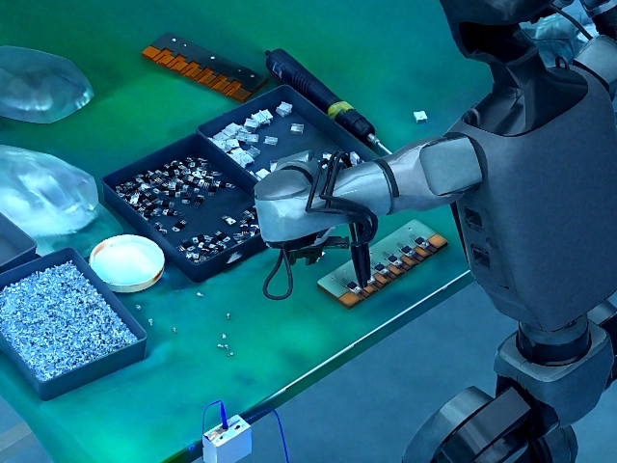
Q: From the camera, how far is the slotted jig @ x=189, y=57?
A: approximately 11.3 ft
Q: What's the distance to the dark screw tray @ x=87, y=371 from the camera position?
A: approximately 9.7 ft
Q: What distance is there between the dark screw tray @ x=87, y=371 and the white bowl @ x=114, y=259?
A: approximately 0.8 ft
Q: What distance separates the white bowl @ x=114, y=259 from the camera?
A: approximately 10.3 ft
